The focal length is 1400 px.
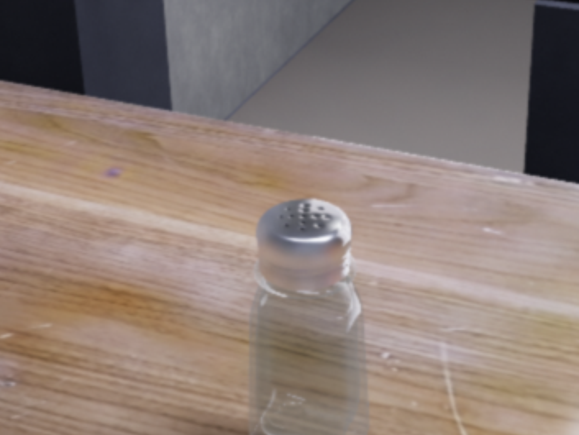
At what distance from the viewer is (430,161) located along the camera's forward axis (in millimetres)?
743

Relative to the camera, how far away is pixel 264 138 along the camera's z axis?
772 millimetres

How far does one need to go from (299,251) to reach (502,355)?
0.146 meters

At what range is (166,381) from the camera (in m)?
0.585

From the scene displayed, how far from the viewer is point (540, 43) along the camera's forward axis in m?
0.942

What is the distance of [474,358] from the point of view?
0.593 m

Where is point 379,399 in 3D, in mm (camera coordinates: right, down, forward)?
(37, 74, 571)

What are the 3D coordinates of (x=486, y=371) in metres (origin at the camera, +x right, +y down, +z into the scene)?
(0.082, 0.064, 0.585)

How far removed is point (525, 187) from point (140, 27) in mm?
551

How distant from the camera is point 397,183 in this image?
2.377 feet

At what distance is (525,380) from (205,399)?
5.20 inches

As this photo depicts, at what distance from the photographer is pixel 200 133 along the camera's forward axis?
2.556ft

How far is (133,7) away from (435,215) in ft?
1.788

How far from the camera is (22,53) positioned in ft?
3.697
